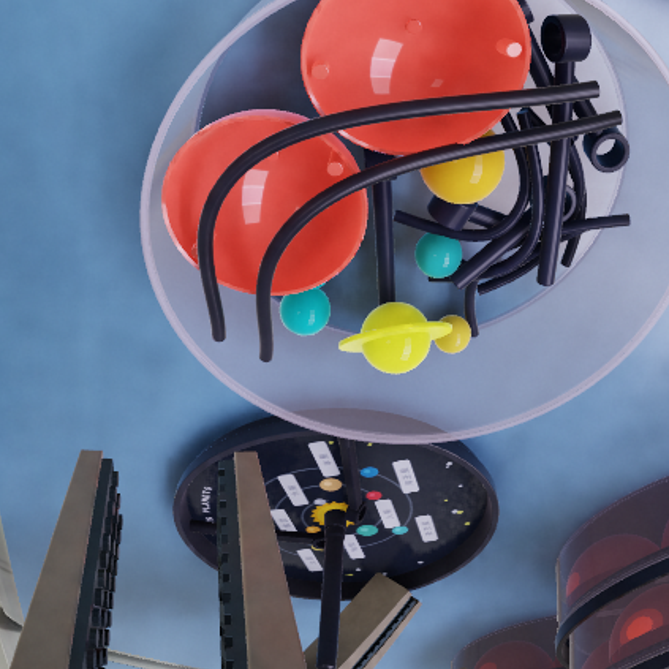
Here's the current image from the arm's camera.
For pixel (411, 8) versus the black rod at pixel (331, 585), the deeper object is the black rod at pixel (331, 585).
The z-distance from the camera to pixel (196, 181) is 16cm.
From the lens, pixel (529, 532) is about 29cm away.
A straight line from the black rod at pixel (331, 585) to pixel (350, 253) would be 14cm long.
The direct distance between pixel (611, 489) and pixel (196, 181) works out to 21cm.
Seen from the camera, of pixel (350, 253) and pixel (611, 489) the further one is pixel (611, 489).
